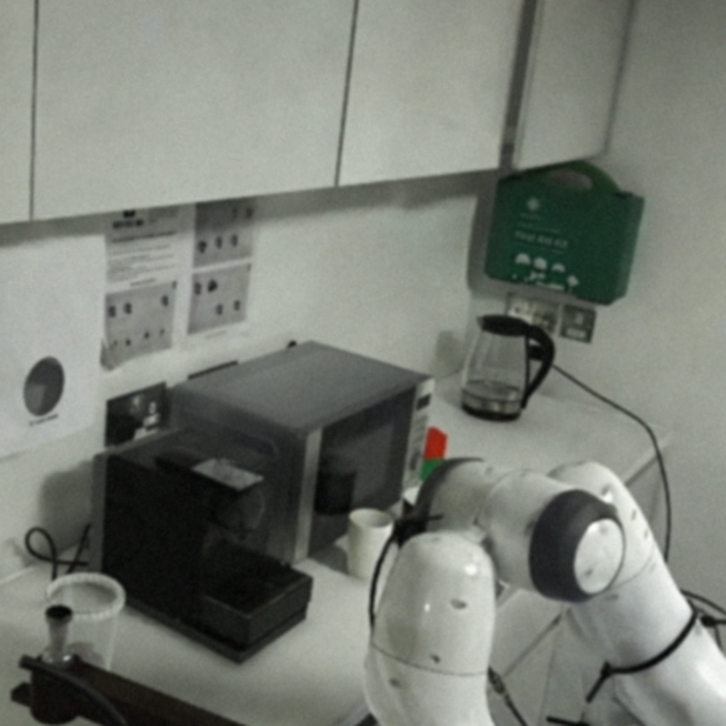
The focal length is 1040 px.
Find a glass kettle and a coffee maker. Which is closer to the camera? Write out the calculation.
Glass kettle: at (503, 345), depth ≈ 246.7 cm
Coffee maker: at (159, 495), depth ≈ 149.3 cm
Depths: 149.3 < 246.7
Closer: coffee maker
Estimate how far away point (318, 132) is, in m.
1.51
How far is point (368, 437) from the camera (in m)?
1.82
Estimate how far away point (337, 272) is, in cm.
221.3
